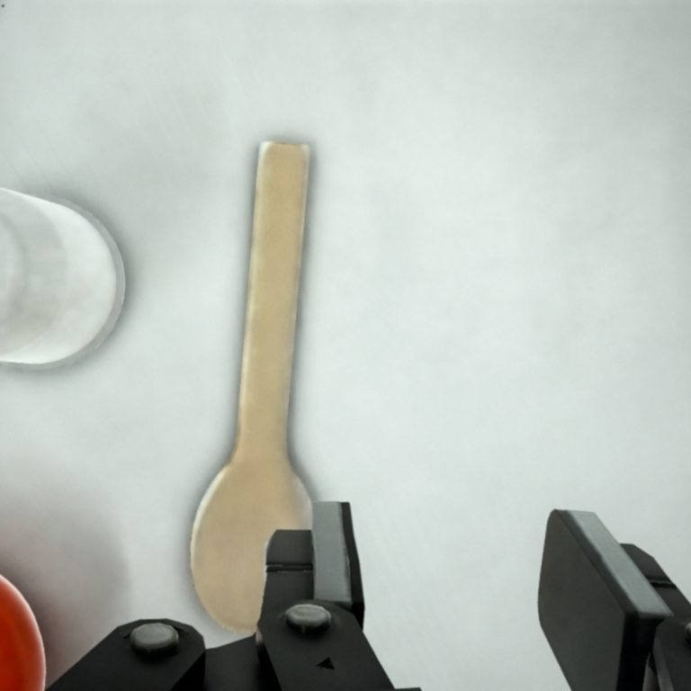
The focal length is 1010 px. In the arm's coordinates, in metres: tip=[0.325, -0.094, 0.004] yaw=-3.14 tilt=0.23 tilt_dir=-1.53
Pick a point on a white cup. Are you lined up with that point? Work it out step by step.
White cup: at (27, 274)
Going straight down, the gripper lands at: (379, 472)
Offset right in the image ≈ -0.080 m
Offset up in the image ≈ 0.046 m
Image right, in the arm's axes = (cos(yaw), sin(yaw)) = (cos(-3.14), sin(-3.14)) = (-1.000, -0.002)
Image up, in the arm's axes = (-sin(yaw), cos(yaw)) = (0.002, -1.000)
Move = offset right · image right + offset up · image up = -0.080 · (-1.000, -0.002) + 0.046 · (0.002, -1.000) = (0.080, -0.046) m
Goal = tip + move = (0.325, -0.094) + (0.080, -0.046) = (0.405, -0.140) m
Length of the move = √(0.080² + (-0.046)²) = 0.092 m
Lined up (within 0.02 m)? 0.092 ≥ 0.02, so no
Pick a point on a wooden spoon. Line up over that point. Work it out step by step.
Wooden spoon: at (234, 582)
Going straight down, the gripper lands at: (379, 472)
Offset right in the image ≈ -0.038 m
Offset up in the image ≈ -0.030 m
Image right, in the arm's axes = (cos(yaw), sin(yaw)) = (cos(-3.14), sin(-3.14)) = (-1.000, -0.002)
Image up, in the arm's axes = (-sin(yaw), cos(yaw)) = (0.002, -1.000)
Move = offset right · image right + offset up · image up = -0.038 · (-1.000, -0.002) + (-0.030) · (0.002, -1.000) = (0.038, 0.030) m
Goal = tip + move = (0.325, -0.094) + (0.038, 0.030) = (0.363, -0.064) m
Length of the move = √(0.038² + 0.030²) = 0.048 m
Lined up before the move (within 0.02 m)? 0.048 ≥ 0.02, so no
